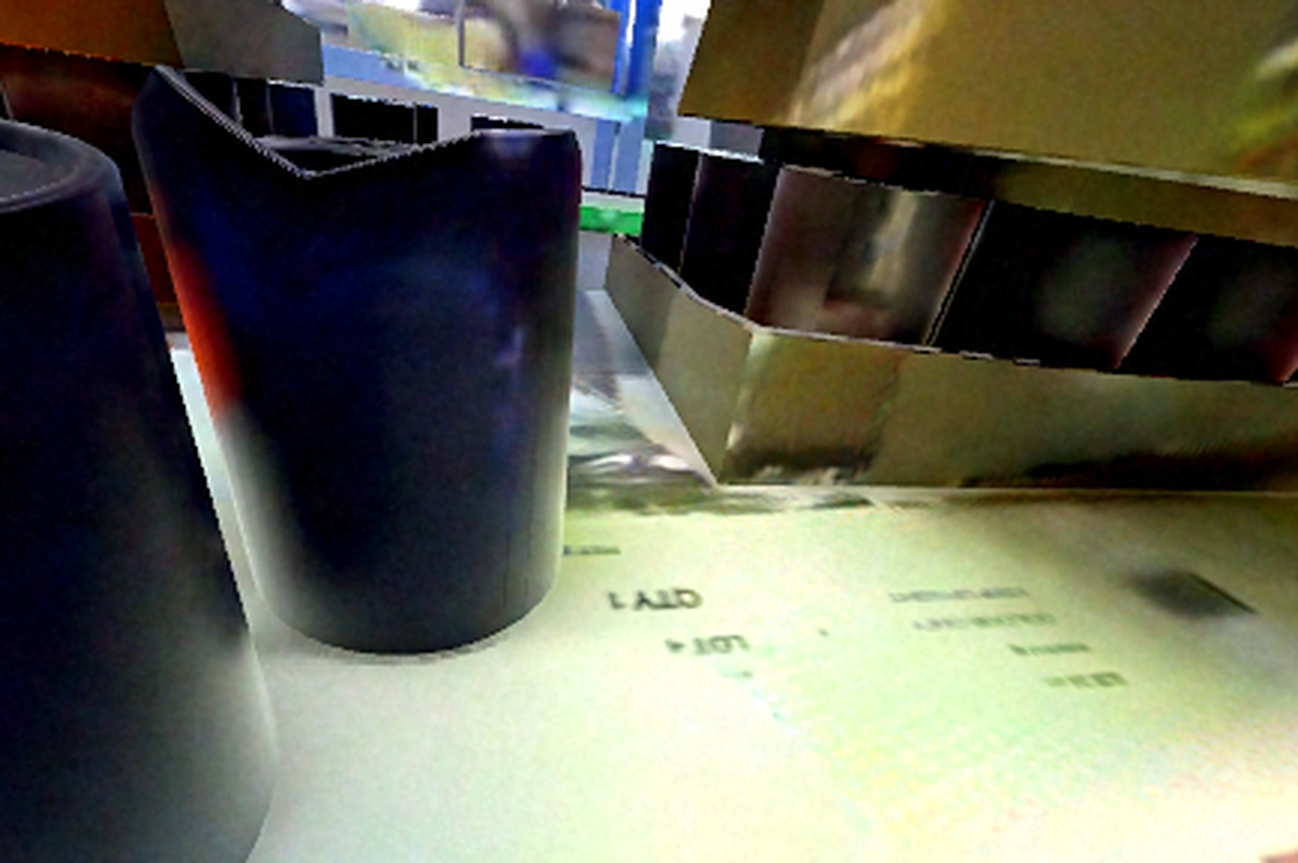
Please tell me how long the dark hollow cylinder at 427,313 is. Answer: 13.4cm
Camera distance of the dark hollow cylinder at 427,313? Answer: 10.8cm
